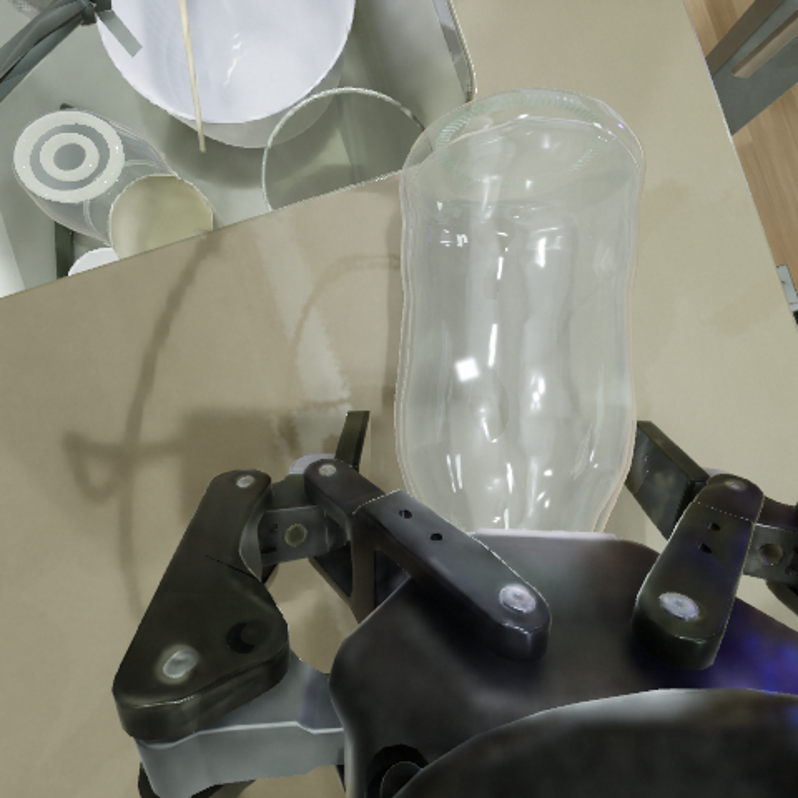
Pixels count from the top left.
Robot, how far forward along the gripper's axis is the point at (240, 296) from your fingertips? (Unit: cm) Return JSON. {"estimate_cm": 3.5}
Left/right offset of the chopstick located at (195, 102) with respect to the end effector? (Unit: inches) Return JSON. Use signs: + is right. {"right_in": -6.8}
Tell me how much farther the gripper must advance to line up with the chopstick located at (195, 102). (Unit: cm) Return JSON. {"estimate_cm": 20.6}
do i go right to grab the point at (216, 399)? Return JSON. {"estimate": false}
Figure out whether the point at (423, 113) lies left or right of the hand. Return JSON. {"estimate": "left"}
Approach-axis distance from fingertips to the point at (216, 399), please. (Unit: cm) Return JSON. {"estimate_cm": 1.8}
